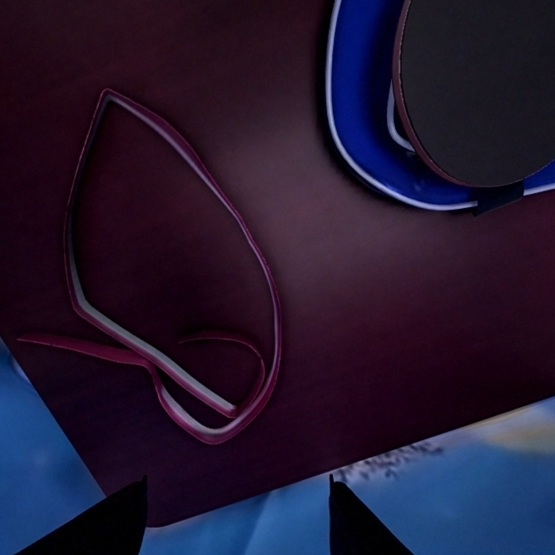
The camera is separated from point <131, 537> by 7.5 cm.
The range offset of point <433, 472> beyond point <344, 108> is 8.2 cm.
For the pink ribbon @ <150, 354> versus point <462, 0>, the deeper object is the pink ribbon @ <150, 354>.
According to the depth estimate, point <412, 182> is 20.9 cm from the camera.
